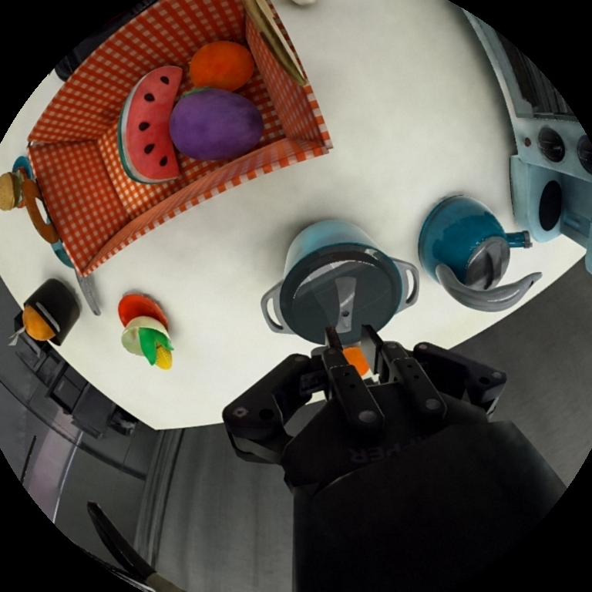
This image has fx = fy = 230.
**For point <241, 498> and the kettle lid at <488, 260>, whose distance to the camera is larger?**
point <241, 498>

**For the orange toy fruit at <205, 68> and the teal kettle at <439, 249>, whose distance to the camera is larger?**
the teal kettle

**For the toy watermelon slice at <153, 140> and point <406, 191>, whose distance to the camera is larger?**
point <406, 191>

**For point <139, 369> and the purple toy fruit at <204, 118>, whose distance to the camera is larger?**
point <139, 369>

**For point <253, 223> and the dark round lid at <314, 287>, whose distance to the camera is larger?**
point <253, 223>

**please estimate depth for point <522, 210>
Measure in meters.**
0.188 m

